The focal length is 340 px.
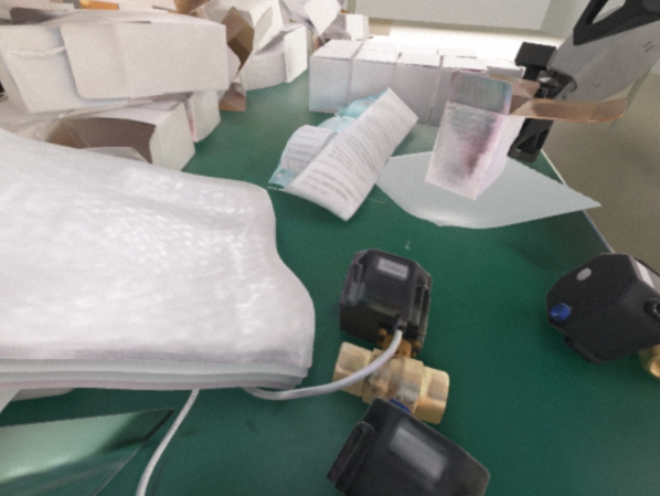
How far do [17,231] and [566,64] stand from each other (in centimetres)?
70.9

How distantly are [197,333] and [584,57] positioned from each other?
655 mm

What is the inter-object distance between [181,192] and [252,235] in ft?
0.246

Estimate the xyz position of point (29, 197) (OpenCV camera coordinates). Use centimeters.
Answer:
(-19.1, -3.2, 21.7)

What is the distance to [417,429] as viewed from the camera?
13.9cm

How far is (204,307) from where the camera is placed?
209mm

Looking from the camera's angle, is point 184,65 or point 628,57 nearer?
point 184,65

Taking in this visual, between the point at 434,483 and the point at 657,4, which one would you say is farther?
the point at 657,4

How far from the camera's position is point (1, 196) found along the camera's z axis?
20.7 cm

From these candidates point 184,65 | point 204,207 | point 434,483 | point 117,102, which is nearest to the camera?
point 434,483

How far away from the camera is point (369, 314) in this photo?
0.713ft

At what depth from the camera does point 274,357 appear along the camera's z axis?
19.2 centimetres

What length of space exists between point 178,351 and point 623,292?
0.265 metres

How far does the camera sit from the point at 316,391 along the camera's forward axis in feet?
0.630

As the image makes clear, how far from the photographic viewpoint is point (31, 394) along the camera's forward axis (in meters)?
0.200

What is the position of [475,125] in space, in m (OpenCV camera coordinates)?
(0.160, -0.135, 0.381)

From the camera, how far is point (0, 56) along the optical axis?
321 mm
